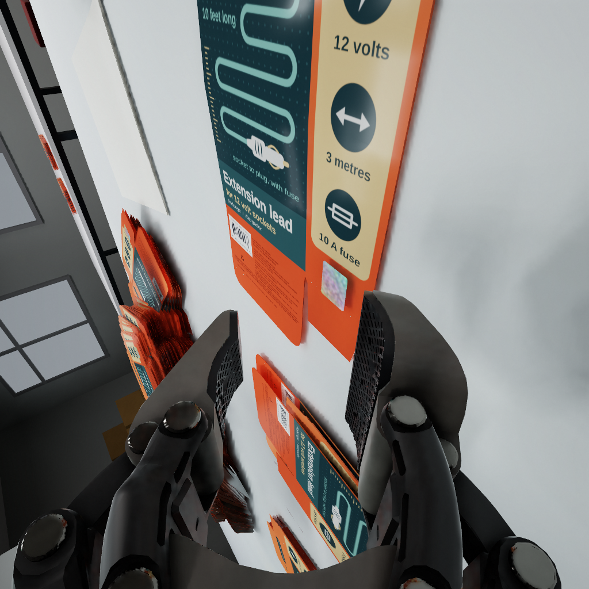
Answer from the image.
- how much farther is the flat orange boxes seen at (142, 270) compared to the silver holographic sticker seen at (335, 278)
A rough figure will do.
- 40cm
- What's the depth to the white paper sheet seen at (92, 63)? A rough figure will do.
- 47cm
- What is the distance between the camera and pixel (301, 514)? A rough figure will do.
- 46cm
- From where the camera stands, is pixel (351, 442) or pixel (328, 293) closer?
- pixel (328, 293)
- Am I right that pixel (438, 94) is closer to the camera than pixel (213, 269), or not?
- yes
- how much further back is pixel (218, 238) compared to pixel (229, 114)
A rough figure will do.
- 12cm
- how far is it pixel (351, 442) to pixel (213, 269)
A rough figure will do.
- 21cm
